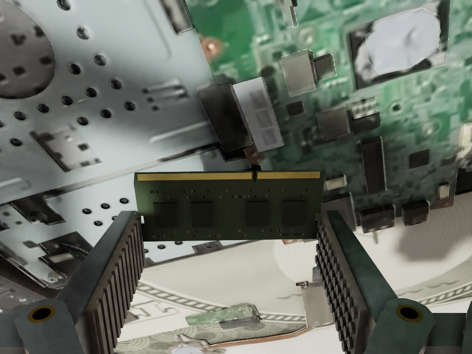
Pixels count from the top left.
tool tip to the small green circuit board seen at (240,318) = 17.9 cm
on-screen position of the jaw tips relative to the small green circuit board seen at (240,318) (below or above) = above
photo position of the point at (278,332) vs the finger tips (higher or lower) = lower
